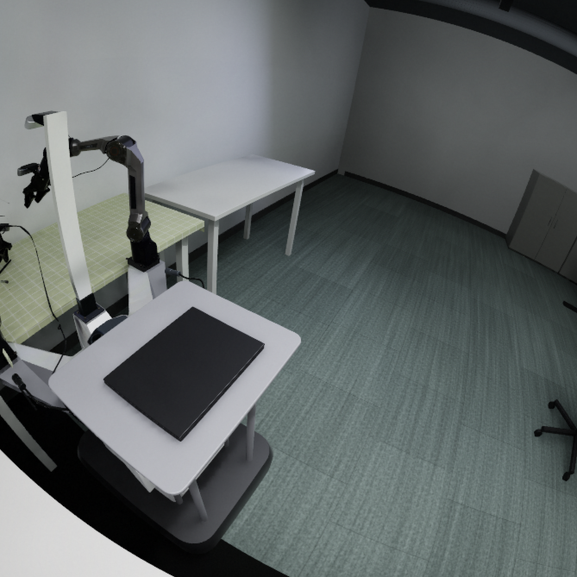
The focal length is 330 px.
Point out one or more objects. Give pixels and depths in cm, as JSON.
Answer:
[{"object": "laptop computer", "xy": [178, 364], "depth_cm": 70.3}]

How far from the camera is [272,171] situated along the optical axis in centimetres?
226.3

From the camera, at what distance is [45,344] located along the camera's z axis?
145.2 cm

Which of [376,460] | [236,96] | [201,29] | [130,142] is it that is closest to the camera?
[130,142]

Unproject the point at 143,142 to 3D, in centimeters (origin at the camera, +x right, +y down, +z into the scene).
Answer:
(-79.9, -82.0, 161.8)

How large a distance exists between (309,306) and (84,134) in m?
1.744

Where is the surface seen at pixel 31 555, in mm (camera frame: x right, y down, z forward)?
(-475, 493, 338)

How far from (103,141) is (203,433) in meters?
0.860

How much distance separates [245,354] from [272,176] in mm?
1669

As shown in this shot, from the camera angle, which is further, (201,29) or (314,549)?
(201,29)

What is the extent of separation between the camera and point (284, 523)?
112.0cm

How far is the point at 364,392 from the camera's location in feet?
5.744

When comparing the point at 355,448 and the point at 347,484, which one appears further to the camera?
the point at 355,448

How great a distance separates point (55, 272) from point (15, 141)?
1.999ft

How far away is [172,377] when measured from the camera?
0.672 m

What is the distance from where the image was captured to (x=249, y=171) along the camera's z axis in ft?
7.200

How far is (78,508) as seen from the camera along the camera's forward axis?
96.2cm

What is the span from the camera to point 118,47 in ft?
3.810
